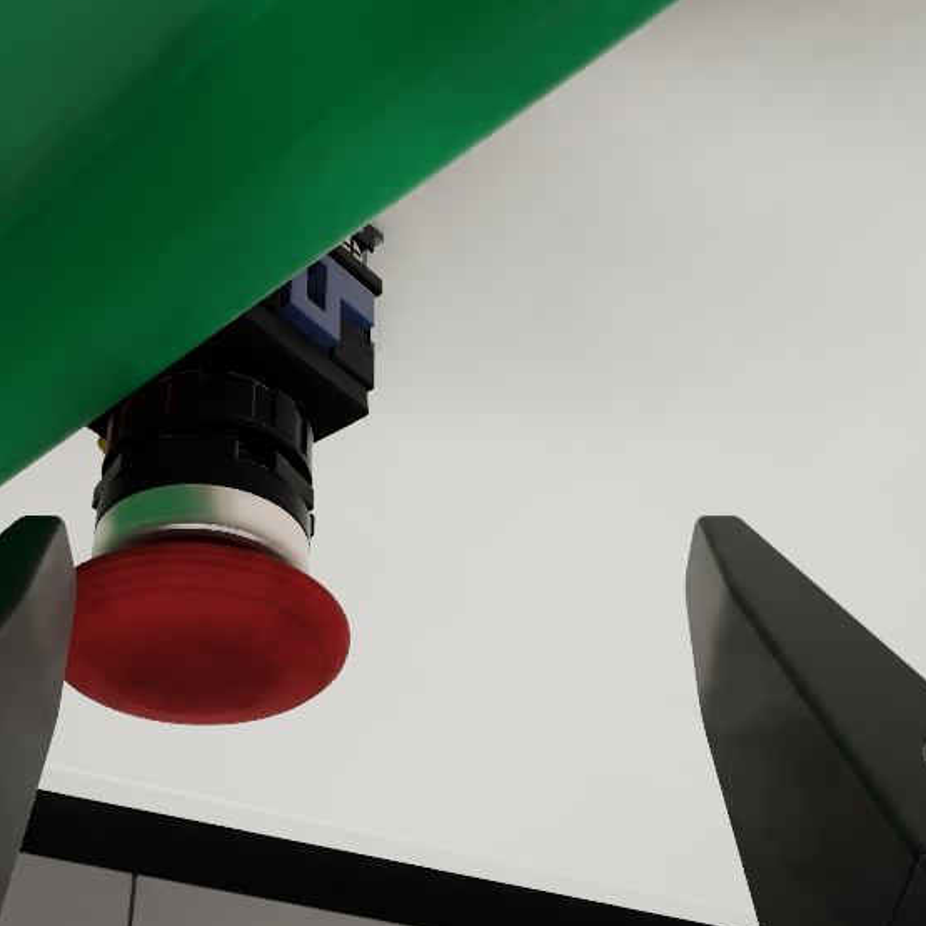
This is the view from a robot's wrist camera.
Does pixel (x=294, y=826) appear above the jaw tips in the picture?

Nope.

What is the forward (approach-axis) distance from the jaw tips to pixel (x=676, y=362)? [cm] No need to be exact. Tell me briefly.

Still 9 cm.

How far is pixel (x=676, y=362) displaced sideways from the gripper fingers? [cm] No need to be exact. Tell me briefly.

Roughly 5 cm right.

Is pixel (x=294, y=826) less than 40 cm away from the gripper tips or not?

Yep

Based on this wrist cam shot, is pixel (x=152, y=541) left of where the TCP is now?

Yep

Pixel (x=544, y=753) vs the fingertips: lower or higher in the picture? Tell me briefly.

In the picture, pixel (x=544, y=753) appears lower than the fingertips.

